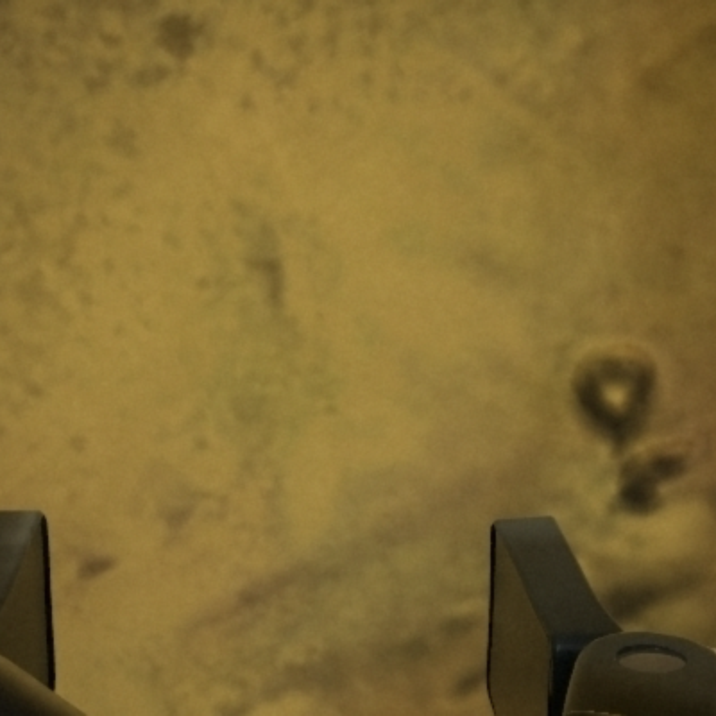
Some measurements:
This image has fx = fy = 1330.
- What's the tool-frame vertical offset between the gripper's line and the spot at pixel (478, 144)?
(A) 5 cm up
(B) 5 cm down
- A
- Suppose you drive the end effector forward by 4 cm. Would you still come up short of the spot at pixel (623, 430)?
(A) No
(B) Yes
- B
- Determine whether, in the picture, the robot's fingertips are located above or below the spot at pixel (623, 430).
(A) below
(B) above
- A
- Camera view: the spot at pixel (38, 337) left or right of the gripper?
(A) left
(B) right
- A
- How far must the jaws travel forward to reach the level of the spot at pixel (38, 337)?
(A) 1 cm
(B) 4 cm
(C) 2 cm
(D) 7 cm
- D
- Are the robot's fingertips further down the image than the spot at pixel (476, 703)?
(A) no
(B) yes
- A
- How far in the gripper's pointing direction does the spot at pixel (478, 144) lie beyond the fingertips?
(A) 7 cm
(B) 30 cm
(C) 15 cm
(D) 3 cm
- A
